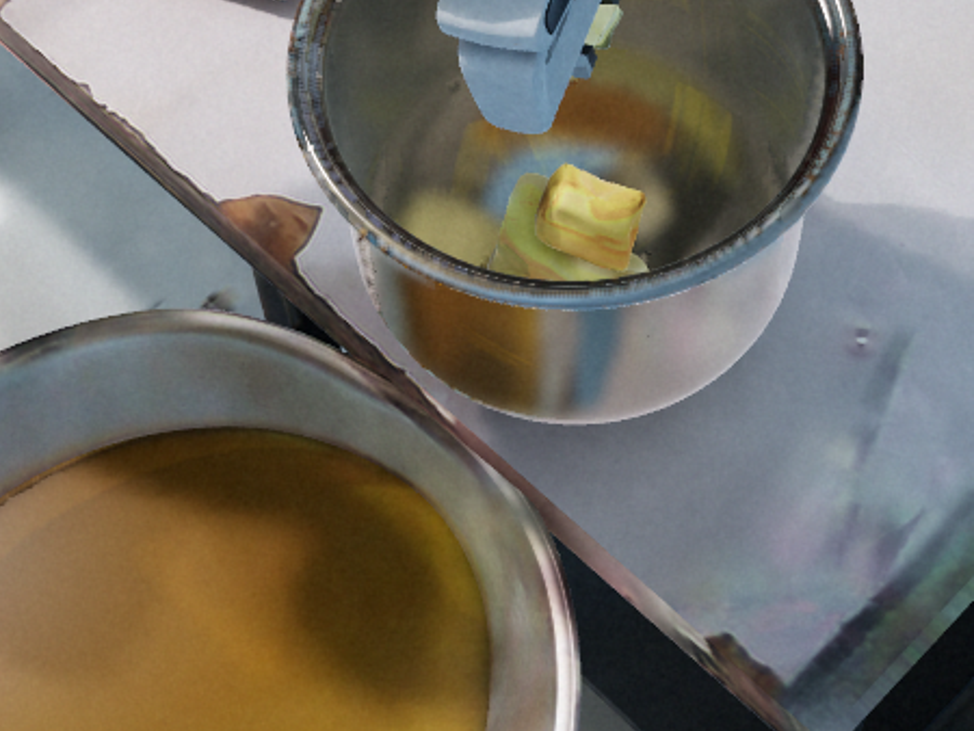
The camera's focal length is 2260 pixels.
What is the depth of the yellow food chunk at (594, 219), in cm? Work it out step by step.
Actual span ≈ 7.0 cm
Endpoints: (541, 199), (635, 235)
Span in pixels = √((635 − 541)² + (235 − 199)²) = 101 px
Distance = focal length × actual span / span in pixels = 2260 × 7.0 / 101 = 156.6 cm
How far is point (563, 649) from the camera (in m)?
1.524
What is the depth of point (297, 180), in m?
1.707
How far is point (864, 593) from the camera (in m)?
1.509
